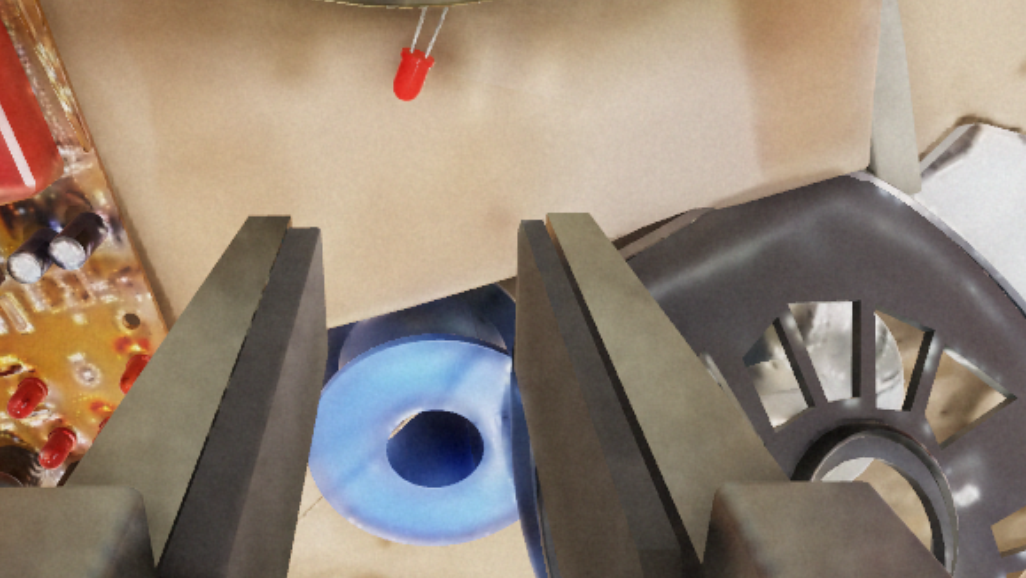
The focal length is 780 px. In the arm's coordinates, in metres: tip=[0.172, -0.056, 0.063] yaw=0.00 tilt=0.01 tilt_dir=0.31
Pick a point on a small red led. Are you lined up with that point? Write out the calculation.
Small red led: pixel (415, 64)
Going straight down, the gripper lands at: (413, 119)
Offset right in the image: about 0.000 m
Offset up in the image: about 0.011 m
Image right, in the arm's axes = (cos(yaw), sin(yaw)) = (cos(0.00), sin(0.00)) = (1.000, 0.000)
Image up, in the arm's axes = (-sin(yaw), cos(yaw)) = (0.000, 1.000)
Move = offset right * image right + offset up * image up = 0.000 * (1.000, 0.000) + 0.011 * (0.000, 1.000) = (0.000, 0.011) m
New position = tip + move = (0.172, -0.056) + (0.000, 0.011) = (0.172, -0.045) m
Distance to move = sqrt(0.000^2 + 0.011^2) = 0.011 m
Lined up (within 0.02 m)? 0.011 < 0.02, so yes
